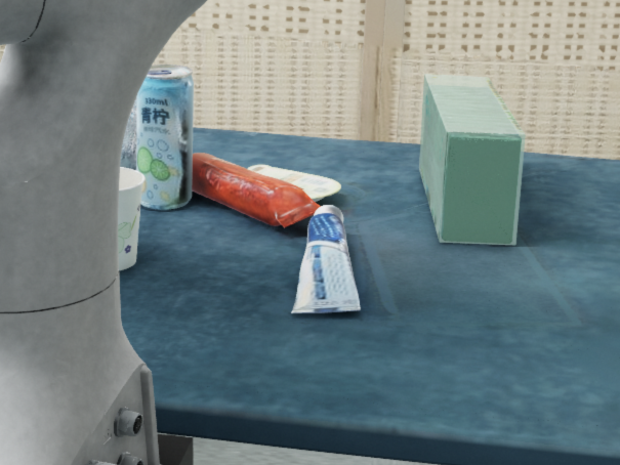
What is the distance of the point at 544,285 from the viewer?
1.115 metres

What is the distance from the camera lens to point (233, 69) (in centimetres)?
208.8

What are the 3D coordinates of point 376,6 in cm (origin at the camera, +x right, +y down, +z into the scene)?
(11.4, -38.6, 206.9)

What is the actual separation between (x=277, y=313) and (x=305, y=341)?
58 mm

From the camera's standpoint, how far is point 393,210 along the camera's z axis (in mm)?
1294

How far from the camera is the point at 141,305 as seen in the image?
105.2cm

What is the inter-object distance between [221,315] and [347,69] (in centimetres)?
114.0

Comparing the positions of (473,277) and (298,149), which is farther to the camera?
(298,149)

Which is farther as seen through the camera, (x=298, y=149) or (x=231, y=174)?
(x=298, y=149)

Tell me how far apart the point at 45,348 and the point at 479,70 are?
155.3 centimetres

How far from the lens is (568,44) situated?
2.102 m

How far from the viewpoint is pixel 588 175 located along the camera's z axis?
142.4 centimetres

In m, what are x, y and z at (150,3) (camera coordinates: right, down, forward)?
(-0.085, -0.122, 0.649)

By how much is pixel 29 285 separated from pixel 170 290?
0.424 meters

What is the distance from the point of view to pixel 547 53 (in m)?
2.108

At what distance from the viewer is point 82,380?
0.684 meters

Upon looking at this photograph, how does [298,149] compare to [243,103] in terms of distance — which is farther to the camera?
[243,103]

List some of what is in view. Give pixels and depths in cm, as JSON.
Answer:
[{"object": "red shiny package", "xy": [244, 185], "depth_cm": 124.6}, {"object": "green box", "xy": [484, 139], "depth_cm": 116.7}]
